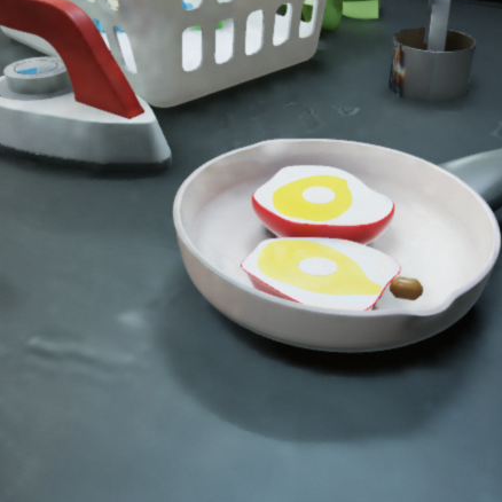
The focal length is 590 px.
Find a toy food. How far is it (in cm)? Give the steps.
Pixel: (363, 211)
Edges: (252, 197), (394, 209)
Span in the image = sqrt((394 - 252)**2 + (209 - 197)**2) = 143 px
True span ~ 5.6 cm
Depth = focal length * true span / span in the image = 590 * 5.6 / 143 = 23.1 cm
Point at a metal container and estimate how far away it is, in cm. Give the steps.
Pixel: (429, 76)
Edges: (396, 32), (475, 41)
Span in the image = sqrt((475 - 396)**2 + (41 - 32)**2) = 80 px
True span ~ 5.1 cm
Depth = focal length * true span / span in the image = 590 * 5.1 / 80 = 37.6 cm
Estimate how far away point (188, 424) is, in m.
0.174
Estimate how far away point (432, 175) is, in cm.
24.5
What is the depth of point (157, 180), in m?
0.291
